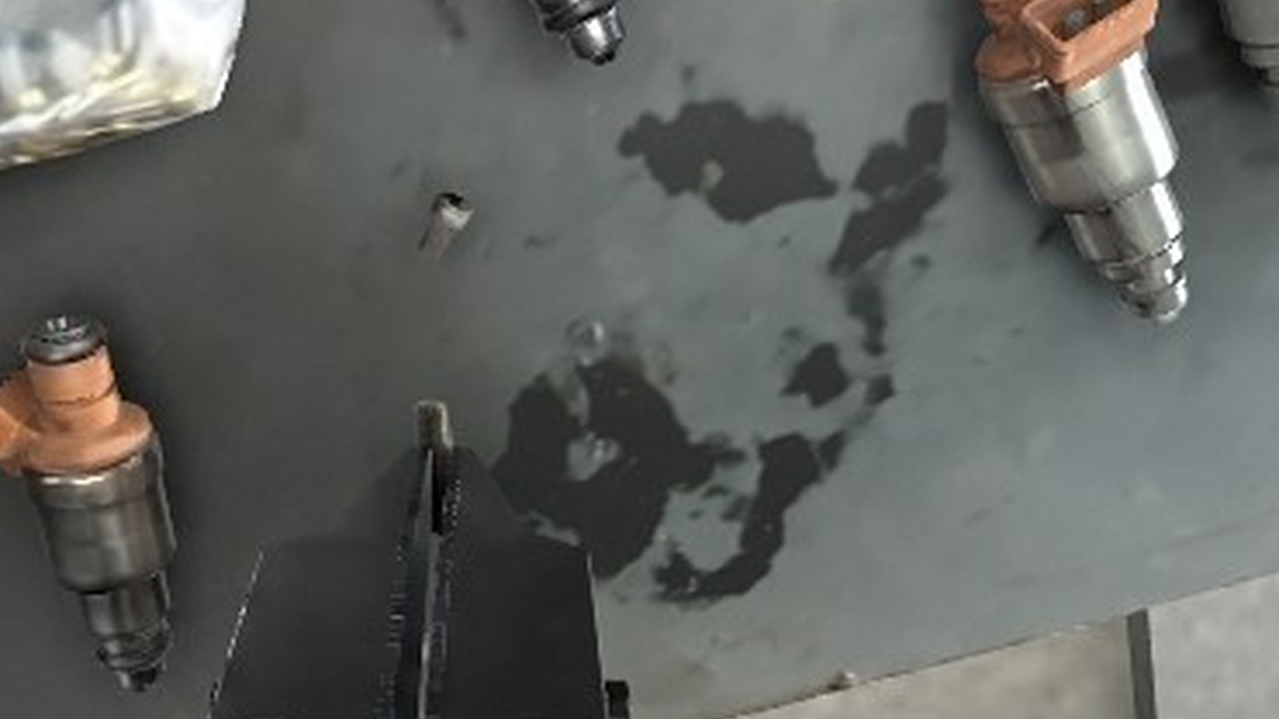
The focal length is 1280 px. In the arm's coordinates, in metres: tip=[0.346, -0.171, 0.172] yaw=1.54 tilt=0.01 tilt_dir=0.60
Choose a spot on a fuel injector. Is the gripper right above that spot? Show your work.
Fuel injector: at (105, 447)
Going straight down, the gripper lands at: (461, 227)
Offset right in the picture ≈ -0.062 m
Offset up in the picture ≈ -0.033 m
Picture right, in the arm's axes = (cos(yaw), sin(yaw)) = (cos(1.54), sin(1.54)) = (0.031, 1.000)
Picture up, in the arm's axes = (-sin(yaw), cos(yaw)) = (-1.000, 0.031)
Move = offset right × picture right + offset up × picture up = -0.062 × (0.031, 1.000) + (-0.033) × (-1.000, 0.031) = (0.031, -0.063) m
Goal = tip + move = (0.346, -0.171) + (0.031, -0.063) = (0.377, -0.234) m
Length of the move = √(0.031² + (-0.063)²) = 0.070 m
Lined up (within 0.02 m)? 0.070 ≥ 0.02, so no
